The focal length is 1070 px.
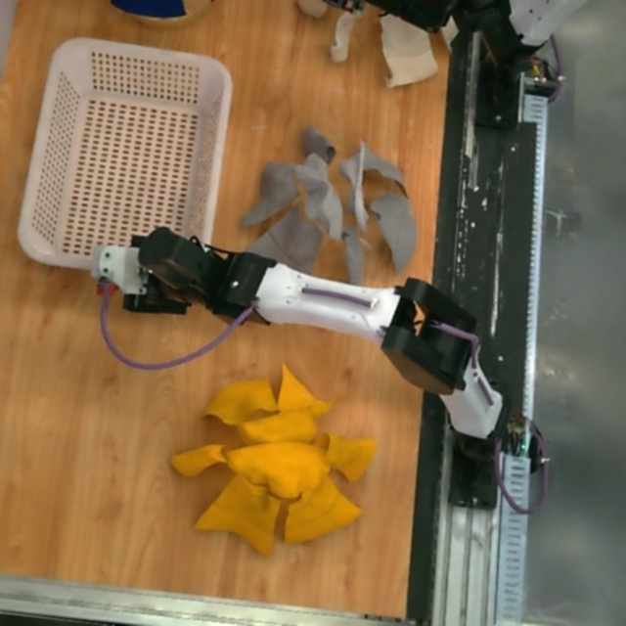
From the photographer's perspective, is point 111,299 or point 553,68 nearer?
point 111,299

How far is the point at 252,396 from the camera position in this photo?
58.96 inches

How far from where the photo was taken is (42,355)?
1.556m

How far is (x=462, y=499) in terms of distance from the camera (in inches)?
61.25

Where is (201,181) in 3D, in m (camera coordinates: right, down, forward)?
(-0.168, -0.198, 1.604)

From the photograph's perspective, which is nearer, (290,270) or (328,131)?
(290,270)

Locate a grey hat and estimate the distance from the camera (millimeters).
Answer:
(322, 150), 1581 millimeters

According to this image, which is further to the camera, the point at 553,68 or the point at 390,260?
the point at 553,68

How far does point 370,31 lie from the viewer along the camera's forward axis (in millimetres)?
1763

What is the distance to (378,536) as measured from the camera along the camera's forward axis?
5.049ft

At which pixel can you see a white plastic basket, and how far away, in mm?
[71,51], 1584 mm

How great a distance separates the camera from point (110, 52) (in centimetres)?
159.1

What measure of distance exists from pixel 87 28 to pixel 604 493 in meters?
1.081

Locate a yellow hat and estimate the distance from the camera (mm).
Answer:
(290, 459), 1404 mm

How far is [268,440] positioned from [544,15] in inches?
29.20

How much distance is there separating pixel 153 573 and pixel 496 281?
67.9 cm

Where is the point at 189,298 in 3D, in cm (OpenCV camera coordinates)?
(-15.9, -1.8, 136.9)

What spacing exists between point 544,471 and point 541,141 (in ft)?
1.776

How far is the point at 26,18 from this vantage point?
1700 millimetres

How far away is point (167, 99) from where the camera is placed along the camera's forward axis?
1.668 metres
